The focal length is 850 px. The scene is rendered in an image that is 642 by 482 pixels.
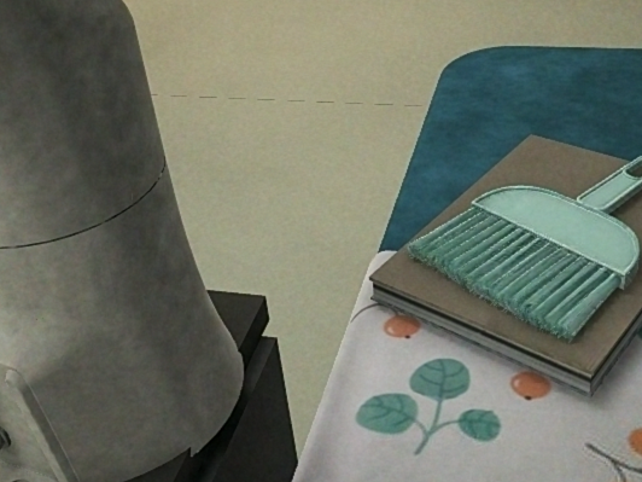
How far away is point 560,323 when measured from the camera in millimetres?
465

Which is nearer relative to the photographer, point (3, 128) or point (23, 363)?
point (3, 128)

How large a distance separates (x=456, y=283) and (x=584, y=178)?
0.489ft

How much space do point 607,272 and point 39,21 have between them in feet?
1.132

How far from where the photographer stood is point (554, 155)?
24.58 inches

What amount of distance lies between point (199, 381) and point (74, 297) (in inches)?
3.55

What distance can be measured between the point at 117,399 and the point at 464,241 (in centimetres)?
23.9

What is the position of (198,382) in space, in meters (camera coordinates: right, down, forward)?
(-0.062, 0.071, 0.437)

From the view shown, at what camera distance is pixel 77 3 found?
324mm

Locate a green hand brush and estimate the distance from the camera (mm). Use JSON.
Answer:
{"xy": [540, 234], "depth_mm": 528}

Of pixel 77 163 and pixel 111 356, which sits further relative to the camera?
pixel 111 356

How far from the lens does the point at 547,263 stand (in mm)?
508

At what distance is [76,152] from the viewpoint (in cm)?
34.3

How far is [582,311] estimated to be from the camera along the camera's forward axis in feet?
1.545

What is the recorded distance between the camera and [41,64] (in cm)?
31.8

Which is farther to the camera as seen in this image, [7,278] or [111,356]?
[111,356]

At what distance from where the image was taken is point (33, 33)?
12.18 inches

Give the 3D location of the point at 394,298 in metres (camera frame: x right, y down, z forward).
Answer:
(0.046, 0.036, 0.528)
